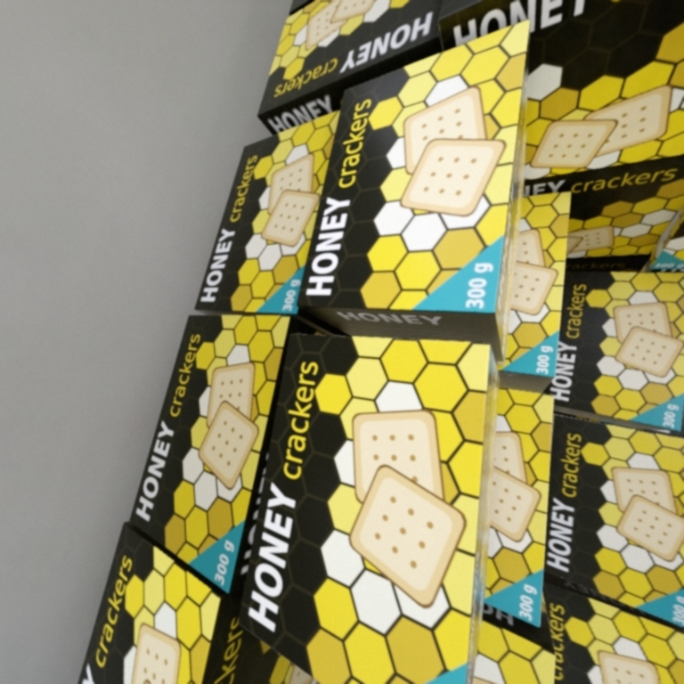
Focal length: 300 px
(1) Estimate depth: the spot at pixel 253,468.
[A] 7.6 centimetres
[B] 3.6 centimetres
[C] 16.0 centimetres
[D] 1.7 centimetres
Solution: C
(2) Find the real distance, not the image one, between the spot at pixel 226,586 and the spot at pixel 284,353.
[A] 25.5 centimetres
[B] 11.8 centimetres
Solution: B
(3) Is the spot at pixel 118,653 more remote from the camera than the spot at pixel 372,451?
[A] No
[B] Yes
Solution: B
(4) The spot at pixel 671,668 — depth?
[A] 23.7 centimetres
[B] 51.4 centimetres
[C] 10.9 centimetres
Solution: A
(5) Find the distance between the spot at pixel 284,353 and the camera.
[A] 10.5 centimetres
[B] 17.3 centimetres
Solution: B
